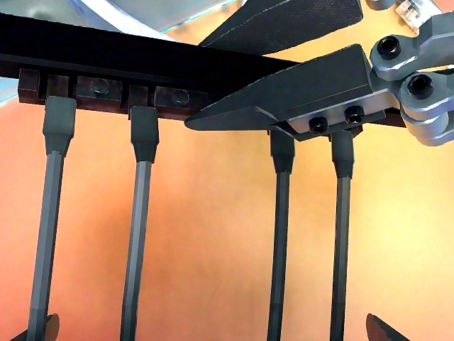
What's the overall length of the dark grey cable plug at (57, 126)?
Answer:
Approximately 0.6 inches.
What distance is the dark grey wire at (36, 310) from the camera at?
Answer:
Close to 4.5 inches.
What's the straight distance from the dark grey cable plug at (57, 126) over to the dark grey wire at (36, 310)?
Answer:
Around 1.9 inches, point to point.
